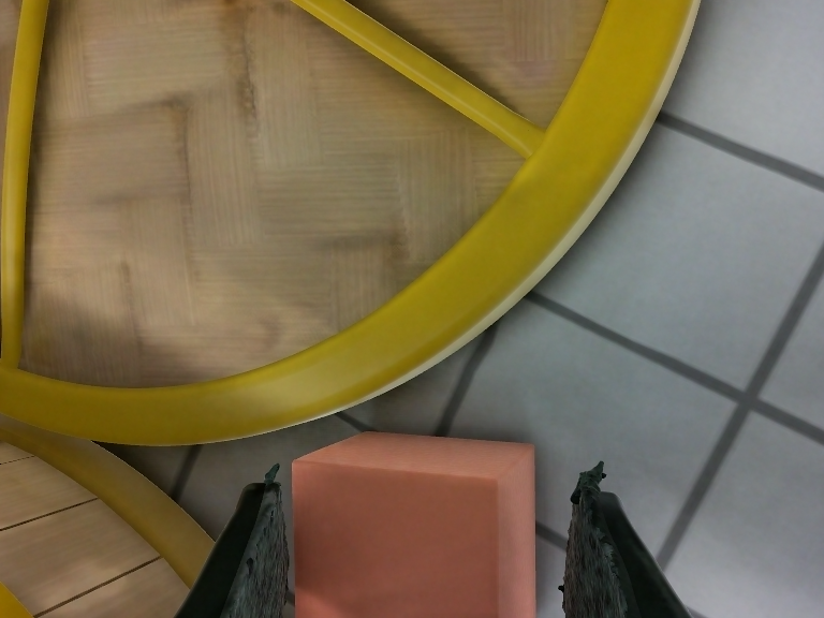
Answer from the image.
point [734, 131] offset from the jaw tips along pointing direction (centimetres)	5
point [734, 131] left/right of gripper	right
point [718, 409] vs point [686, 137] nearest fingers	point [718, 409]
